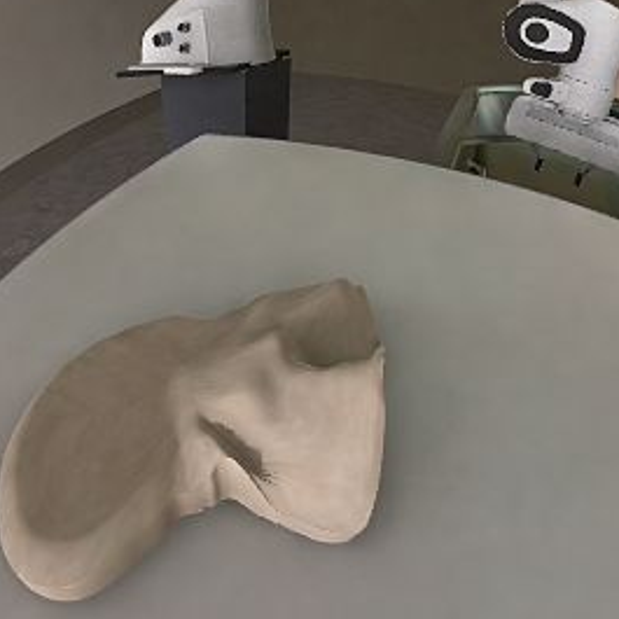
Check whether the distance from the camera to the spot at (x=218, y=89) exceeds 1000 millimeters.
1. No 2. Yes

1

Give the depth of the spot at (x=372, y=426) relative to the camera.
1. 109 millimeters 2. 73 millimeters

1

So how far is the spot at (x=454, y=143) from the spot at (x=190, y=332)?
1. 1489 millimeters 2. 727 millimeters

2

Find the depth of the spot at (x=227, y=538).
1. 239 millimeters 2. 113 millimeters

2

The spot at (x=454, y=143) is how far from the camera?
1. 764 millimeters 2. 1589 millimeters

1

